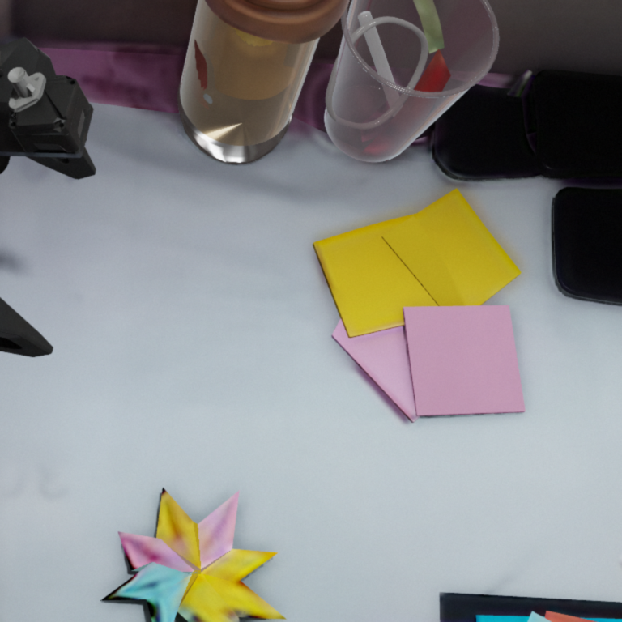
The range from the camera to the pink paper square near (456,364) is 86.2 cm.
The estimated depth of the yellow paper sheets near (457,217) from the camera is 90.8 cm.
Pixel (339,465) has a depth from the camera of 82.8 cm.
